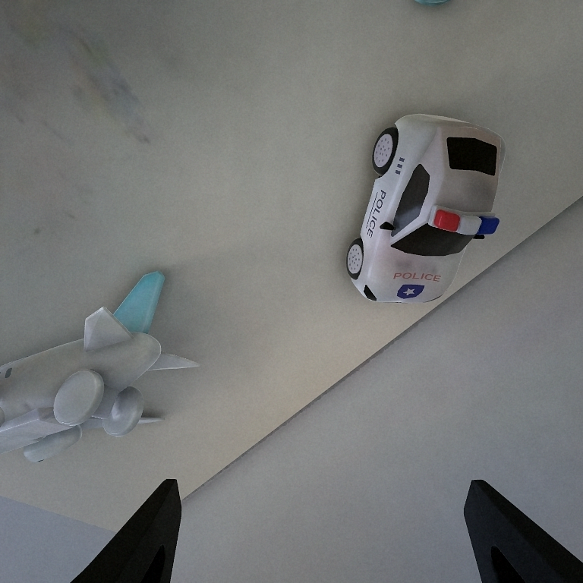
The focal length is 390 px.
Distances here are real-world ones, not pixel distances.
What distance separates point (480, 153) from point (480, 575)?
0.733ft

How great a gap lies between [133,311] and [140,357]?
0.04 meters

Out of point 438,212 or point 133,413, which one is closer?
point 438,212

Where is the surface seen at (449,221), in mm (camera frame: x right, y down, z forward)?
(95, -42, 238)

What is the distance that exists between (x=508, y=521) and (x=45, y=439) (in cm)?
32.7

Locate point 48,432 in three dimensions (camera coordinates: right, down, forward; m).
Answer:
(-0.164, 0.095, 0.267)

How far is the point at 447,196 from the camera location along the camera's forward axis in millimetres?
242

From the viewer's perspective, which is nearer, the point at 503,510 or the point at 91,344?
the point at 503,510

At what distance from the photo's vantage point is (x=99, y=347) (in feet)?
0.82

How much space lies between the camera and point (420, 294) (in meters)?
0.31

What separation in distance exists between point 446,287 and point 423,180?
98 mm

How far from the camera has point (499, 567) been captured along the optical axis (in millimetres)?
96

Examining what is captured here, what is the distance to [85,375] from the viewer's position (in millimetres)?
240

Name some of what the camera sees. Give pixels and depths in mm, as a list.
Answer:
- white toy airplane (86,397): 232 mm

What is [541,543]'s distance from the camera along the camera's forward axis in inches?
3.21

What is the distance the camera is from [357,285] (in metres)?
0.30

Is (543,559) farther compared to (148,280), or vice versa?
(148,280)

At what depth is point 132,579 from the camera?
79 millimetres
